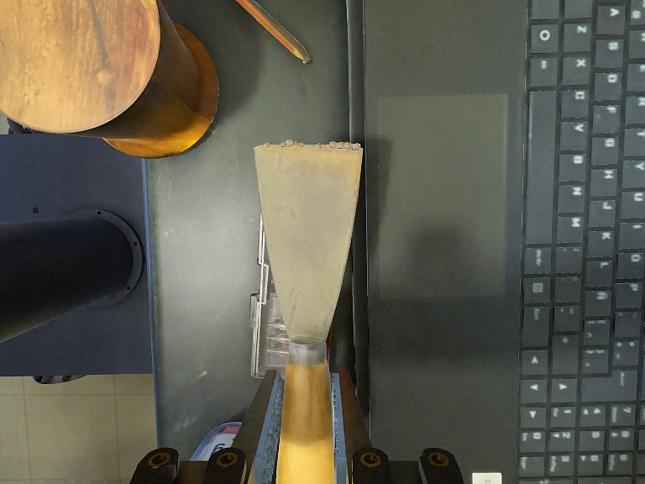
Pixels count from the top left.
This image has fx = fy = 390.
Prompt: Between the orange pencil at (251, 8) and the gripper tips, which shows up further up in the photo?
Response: In the photo, the orange pencil at (251, 8) appears further up.

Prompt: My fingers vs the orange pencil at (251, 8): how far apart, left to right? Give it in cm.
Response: Something like 3.9 centimetres to the left.

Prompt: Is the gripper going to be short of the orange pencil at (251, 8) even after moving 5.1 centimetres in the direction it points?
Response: Yes.

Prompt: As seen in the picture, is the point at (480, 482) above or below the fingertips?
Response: In the picture, the point at (480, 482) is below the fingertips.

